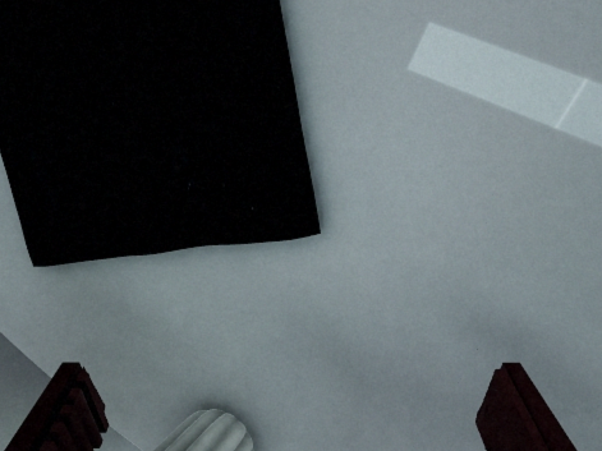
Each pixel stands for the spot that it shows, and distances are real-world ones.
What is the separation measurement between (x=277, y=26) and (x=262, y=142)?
58 millimetres

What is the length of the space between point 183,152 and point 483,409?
0.663ft

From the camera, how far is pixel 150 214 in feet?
0.86

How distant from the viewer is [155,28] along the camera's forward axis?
9.22 inches

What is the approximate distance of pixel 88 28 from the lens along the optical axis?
252 millimetres

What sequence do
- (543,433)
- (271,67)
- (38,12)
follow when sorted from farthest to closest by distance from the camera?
(38,12) > (271,67) > (543,433)

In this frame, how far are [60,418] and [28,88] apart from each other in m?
0.28

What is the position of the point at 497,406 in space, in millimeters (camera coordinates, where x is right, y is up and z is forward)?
(44, -41, 94)

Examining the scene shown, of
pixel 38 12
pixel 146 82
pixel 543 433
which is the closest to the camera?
pixel 543 433

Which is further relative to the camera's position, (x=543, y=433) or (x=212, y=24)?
(x=212, y=24)

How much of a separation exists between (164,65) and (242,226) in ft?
0.34

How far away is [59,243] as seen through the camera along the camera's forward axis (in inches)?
11.81

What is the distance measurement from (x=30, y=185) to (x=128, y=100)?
0.12 m

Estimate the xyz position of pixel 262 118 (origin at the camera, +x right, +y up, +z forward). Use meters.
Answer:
(-0.020, 0.057, 0.219)

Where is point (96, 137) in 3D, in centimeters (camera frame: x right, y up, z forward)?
(-13.5, 5.8, 26.9)

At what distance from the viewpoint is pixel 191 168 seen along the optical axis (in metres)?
0.24

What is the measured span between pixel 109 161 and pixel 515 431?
26.3 cm

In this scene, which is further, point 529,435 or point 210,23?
point 210,23

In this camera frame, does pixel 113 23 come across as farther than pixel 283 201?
Yes

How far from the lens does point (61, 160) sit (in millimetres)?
286

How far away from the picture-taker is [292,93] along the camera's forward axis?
0.21 metres

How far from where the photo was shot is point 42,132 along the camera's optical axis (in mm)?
288

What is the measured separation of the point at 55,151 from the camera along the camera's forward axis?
28.7 cm
